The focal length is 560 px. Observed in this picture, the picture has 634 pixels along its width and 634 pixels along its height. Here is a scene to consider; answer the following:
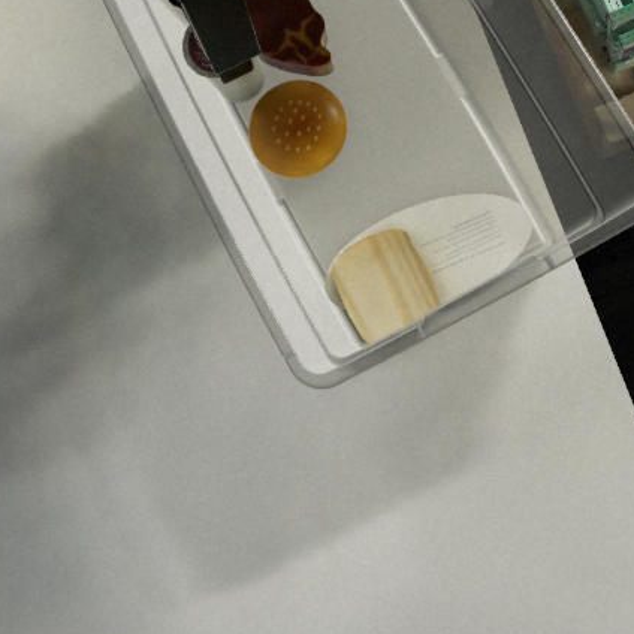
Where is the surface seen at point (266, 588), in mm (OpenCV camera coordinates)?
(-32, 182, 373)

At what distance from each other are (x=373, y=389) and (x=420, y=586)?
131 mm

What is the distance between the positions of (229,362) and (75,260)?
0.144 m

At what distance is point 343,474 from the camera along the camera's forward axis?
0.373 m

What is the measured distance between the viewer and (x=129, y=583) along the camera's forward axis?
395 mm

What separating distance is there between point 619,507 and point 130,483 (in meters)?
0.328

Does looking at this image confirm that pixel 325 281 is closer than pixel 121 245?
Yes

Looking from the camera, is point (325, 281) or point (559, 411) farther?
point (325, 281)

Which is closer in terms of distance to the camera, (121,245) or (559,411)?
(559,411)

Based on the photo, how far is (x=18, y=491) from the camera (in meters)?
0.423

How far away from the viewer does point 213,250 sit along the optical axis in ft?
1.370

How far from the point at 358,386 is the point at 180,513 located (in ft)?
0.498

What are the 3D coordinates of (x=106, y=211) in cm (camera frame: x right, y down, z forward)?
(-15.4, -7.8, 44.1)

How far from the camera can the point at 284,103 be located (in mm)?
398

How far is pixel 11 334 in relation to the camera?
17.46 inches

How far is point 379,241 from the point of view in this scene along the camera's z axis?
14.77 inches

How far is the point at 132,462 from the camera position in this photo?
407 millimetres
